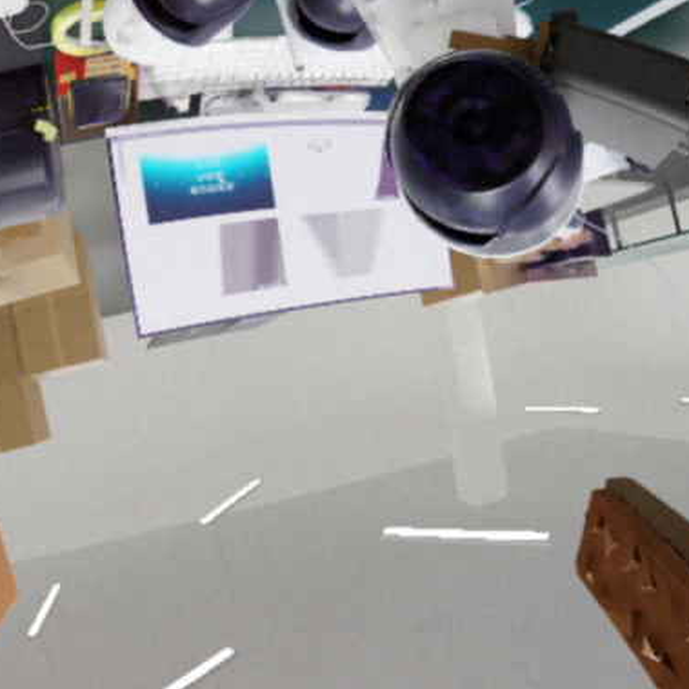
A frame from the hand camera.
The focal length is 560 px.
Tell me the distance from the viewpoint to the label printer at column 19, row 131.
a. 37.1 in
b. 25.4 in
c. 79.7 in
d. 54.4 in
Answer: b
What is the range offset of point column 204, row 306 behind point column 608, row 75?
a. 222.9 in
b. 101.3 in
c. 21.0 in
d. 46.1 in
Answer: c
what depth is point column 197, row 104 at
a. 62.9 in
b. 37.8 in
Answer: b
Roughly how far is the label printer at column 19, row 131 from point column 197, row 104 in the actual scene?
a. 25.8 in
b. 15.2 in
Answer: b
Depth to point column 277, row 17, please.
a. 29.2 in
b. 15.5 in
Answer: a
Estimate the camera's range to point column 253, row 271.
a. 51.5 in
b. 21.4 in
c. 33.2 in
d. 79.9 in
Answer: c
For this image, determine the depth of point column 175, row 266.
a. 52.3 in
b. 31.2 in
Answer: b
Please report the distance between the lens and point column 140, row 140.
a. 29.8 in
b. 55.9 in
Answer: a
